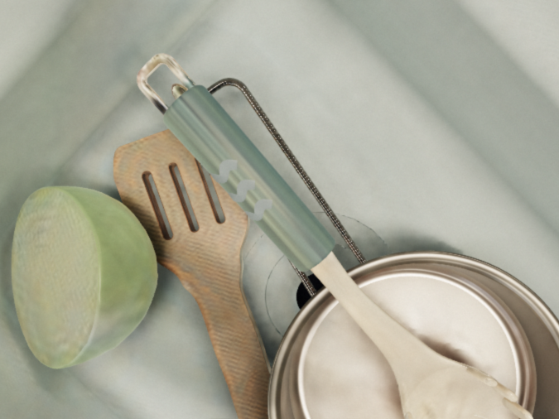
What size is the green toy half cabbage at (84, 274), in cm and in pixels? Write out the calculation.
Real size ≈ 5.3 cm
Opposite edges: (84, 187), (84, 361)
Size in the image = 361 - 187 = 174 px
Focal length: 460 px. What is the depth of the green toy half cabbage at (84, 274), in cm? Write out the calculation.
Depth = focal length * real size / size in the image = 460 * 5.3 / 174 = 14.0 cm
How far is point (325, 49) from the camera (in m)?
0.165
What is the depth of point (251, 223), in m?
0.172
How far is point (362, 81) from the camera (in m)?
0.166
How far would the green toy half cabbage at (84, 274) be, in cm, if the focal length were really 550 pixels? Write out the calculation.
Depth = focal length * real size / size in the image = 550 * 5.3 / 174 = 16.8 cm
